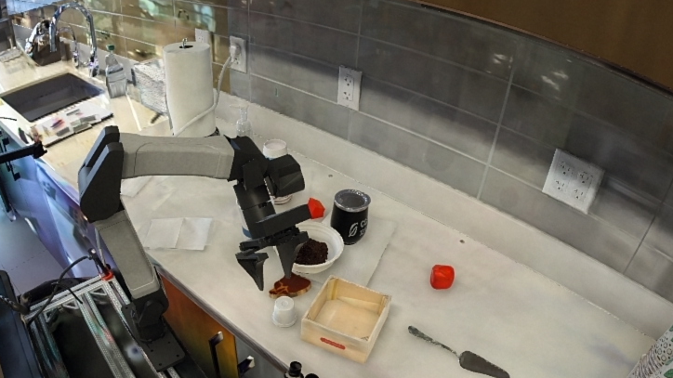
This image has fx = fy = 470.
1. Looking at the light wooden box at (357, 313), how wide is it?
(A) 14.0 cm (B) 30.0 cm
A
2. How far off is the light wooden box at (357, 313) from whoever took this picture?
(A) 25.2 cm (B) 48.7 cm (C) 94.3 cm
C
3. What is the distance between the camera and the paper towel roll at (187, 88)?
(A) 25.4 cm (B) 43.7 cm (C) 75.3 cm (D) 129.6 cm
D
